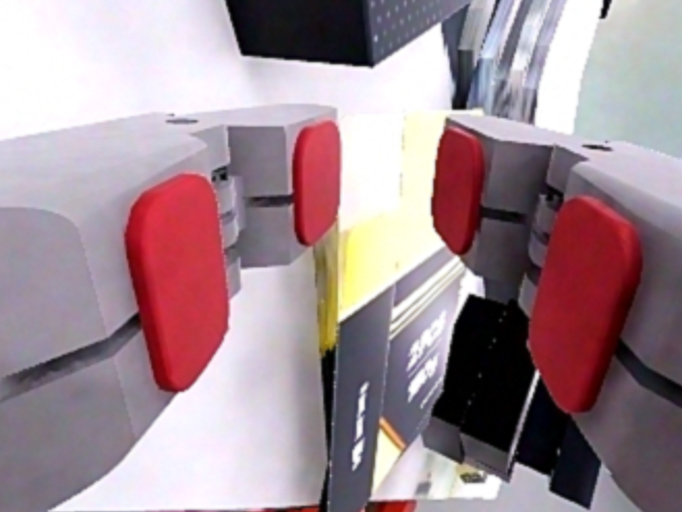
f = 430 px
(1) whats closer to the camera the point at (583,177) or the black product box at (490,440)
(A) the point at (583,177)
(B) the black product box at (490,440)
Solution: A
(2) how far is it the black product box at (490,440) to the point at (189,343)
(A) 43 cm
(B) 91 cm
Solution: A
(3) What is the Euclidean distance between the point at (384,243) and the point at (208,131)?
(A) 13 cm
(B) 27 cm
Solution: A
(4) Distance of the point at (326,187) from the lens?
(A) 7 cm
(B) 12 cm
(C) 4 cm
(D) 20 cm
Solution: B
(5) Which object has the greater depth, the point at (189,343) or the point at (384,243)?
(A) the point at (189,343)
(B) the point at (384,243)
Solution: B
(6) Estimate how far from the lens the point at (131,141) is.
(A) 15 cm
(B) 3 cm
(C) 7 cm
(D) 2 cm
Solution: C
